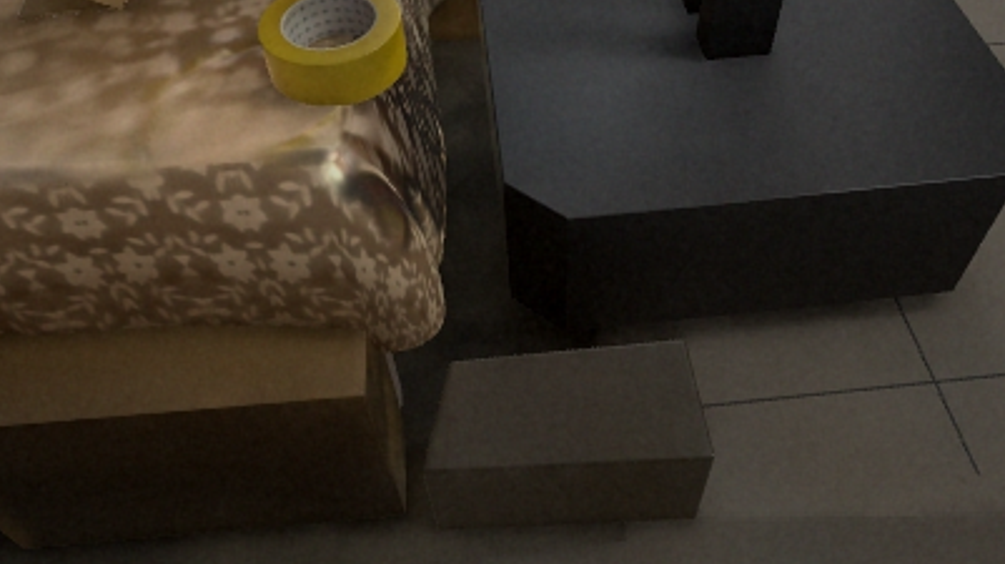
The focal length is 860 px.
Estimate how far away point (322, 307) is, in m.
0.76
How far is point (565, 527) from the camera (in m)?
0.93
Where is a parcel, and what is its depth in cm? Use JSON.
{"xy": [191, 412], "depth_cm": 74.2}
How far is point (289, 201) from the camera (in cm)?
69.1
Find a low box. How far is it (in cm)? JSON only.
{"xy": [499, 462], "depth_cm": 82.0}
